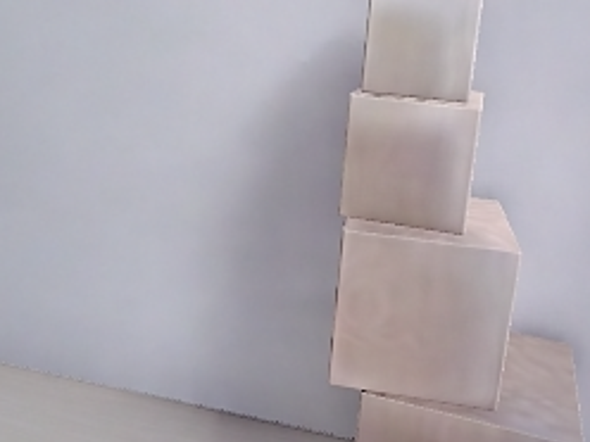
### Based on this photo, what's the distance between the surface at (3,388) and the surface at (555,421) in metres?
0.289 metres

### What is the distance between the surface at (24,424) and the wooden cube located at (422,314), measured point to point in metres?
0.226 metres

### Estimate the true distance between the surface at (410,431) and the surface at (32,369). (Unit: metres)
0.242 metres

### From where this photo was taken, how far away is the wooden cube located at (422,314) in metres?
0.265 metres

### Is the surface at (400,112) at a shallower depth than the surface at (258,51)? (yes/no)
yes

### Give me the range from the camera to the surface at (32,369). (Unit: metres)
0.418 metres

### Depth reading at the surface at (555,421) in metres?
0.271 metres

